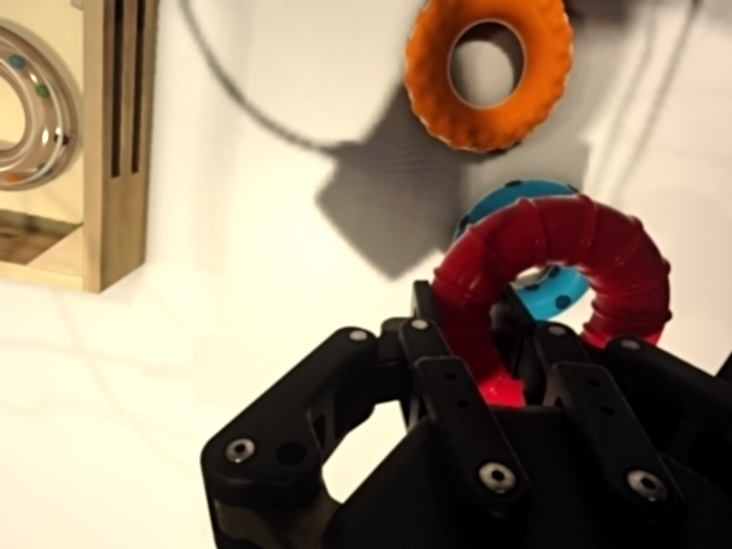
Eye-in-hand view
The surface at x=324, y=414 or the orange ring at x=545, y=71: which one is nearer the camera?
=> The surface at x=324, y=414
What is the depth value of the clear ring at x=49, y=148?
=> 215 mm
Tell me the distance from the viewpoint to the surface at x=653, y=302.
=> 146 mm
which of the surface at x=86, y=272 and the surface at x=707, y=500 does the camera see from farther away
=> The surface at x=86, y=272
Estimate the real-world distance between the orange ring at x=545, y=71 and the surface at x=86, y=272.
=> 260 mm
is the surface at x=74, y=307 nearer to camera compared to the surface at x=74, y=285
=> Nope
